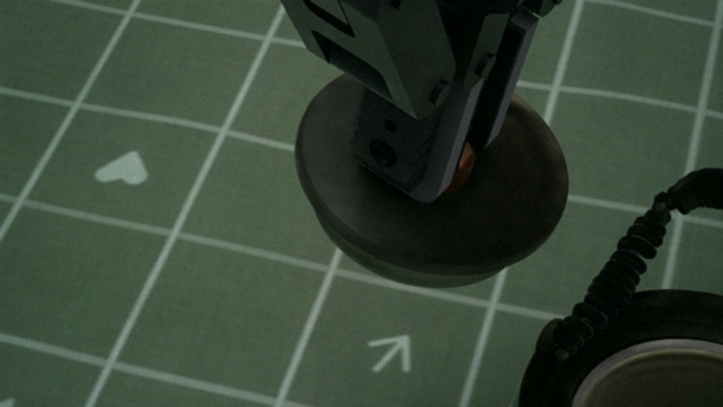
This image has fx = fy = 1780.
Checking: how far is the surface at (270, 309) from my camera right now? Around 49.0 cm
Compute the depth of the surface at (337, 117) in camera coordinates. Around 37.8 cm
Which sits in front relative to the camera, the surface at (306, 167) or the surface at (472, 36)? The surface at (472, 36)
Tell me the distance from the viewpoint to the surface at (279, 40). Around 57.6 cm
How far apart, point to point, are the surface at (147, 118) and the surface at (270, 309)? Around 8.9 cm
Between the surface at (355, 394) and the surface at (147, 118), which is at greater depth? The surface at (147, 118)
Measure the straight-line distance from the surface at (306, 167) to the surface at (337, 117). Around 1.6 cm
